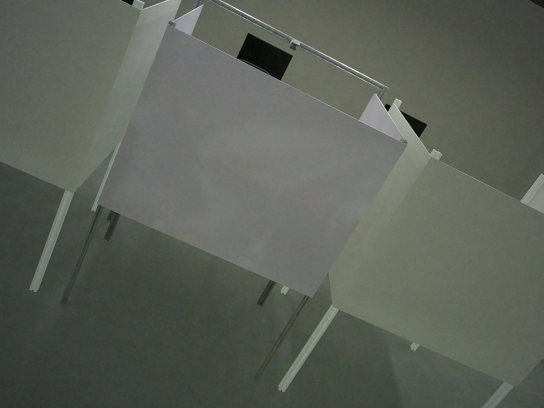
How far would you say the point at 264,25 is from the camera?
3.406 metres

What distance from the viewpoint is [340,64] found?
137.47 inches

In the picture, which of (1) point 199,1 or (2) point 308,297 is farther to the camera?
(1) point 199,1

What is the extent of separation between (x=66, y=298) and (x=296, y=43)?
2034mm

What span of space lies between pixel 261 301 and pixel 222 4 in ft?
6.736

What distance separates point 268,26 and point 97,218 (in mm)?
1578

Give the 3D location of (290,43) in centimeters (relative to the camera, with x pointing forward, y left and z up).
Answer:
(341.1, -11.8, 100.0)

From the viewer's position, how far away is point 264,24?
3404 mm

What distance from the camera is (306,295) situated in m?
3.025

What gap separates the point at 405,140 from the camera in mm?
2642

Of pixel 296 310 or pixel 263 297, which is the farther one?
pixel 263 297

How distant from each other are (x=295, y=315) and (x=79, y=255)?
1.231 metres

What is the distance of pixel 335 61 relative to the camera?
348.5cm

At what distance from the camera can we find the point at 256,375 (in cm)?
327.1

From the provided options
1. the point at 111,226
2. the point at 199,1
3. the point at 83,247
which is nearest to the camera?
the point at 83,247

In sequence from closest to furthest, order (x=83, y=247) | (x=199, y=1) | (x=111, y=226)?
(x=83, y=247), (x=199, y=1), (x=111, y=226)

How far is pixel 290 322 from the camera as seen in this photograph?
122.04 inches

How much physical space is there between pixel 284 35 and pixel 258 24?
0.571ft

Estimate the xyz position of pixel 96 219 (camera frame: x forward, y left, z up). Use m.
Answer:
(2.863, 0.920, -0.084)

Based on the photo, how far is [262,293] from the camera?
3972mm

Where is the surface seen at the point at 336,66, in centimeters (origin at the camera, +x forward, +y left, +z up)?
(349.8, -41.3, 87.9)

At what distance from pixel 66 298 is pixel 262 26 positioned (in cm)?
200.5
